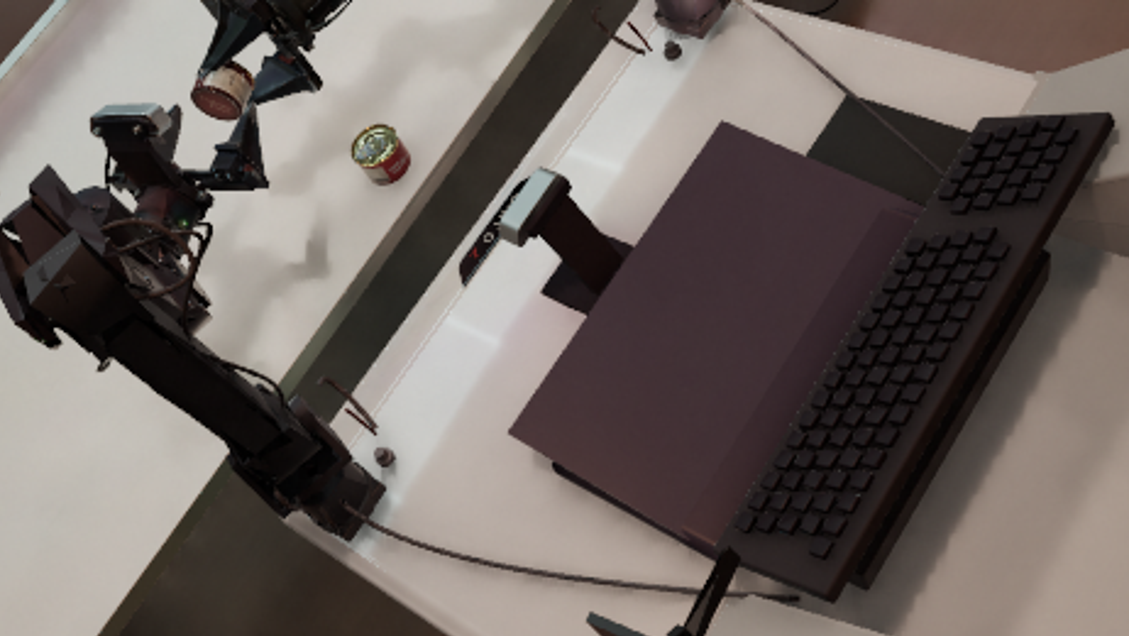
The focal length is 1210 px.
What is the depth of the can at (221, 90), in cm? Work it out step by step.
Actual size ≈ 6.1 cm
Edge pixels: (210, 117), (234, 61)
Size in the image = √((234 − 210)² + (117 − 61)²) = 61 px
Depth = focal length × actual size / size in the image = 1210 × 6.1 / 61 = 121.0 cm
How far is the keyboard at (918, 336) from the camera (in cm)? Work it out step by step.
Actual size ≈ 11.2 cm
Edge pixels: (865, 303), (989, 380)
Size in the image = √((989 − 865)² + (380 − 303)²) = 146 px
Depth = focal length × actual size / size in the image = 1210 × 11.2 / 146 = 92.8 cm
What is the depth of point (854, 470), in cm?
87.5
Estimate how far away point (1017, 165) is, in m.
0.957
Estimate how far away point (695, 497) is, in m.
0.976
